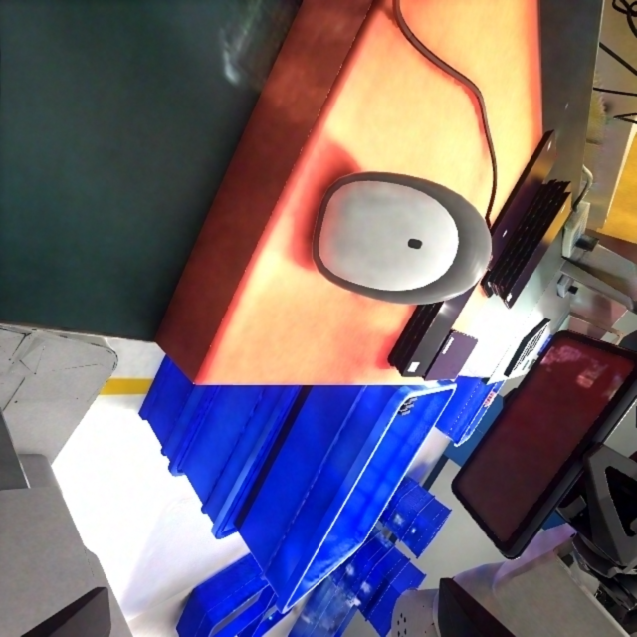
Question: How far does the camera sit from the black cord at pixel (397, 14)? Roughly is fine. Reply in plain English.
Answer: 7 inches or so.

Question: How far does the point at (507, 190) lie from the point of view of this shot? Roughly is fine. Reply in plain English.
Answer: The camera is 17 inches from the point at (507, 190).

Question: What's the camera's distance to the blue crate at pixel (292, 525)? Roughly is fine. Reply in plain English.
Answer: Maybe 34 inches.

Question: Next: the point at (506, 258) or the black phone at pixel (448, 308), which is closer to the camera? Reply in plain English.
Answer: That's the black phone at pixel (448, 308).

